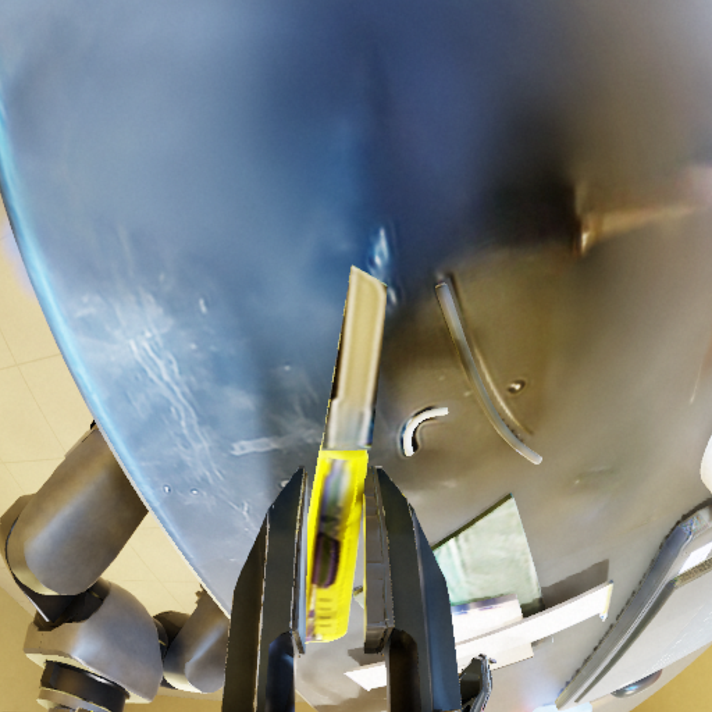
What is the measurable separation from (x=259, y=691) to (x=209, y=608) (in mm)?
454

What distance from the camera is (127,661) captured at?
0.979 ft

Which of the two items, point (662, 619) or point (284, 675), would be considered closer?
point (284, 675)

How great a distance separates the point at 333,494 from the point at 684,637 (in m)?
0.50

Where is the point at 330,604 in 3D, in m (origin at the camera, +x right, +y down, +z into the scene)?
(-0.008, 0.089, 0.137)

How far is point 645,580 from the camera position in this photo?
24.5 cm

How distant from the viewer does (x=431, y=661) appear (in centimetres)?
7.4

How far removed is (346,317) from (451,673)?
0.08 metres

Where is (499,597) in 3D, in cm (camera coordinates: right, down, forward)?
(8.7, 14.3, 21.9)

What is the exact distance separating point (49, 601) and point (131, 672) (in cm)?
10.5

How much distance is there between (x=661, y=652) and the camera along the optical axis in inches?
12.44

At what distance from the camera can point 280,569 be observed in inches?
3.34

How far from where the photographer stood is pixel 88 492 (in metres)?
0.31

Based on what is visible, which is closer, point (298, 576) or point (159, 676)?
point (298, 576)

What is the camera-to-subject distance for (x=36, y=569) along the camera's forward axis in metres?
0.26

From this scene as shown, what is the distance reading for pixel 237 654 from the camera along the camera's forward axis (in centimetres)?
7.4

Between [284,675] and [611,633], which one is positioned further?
[611,633]
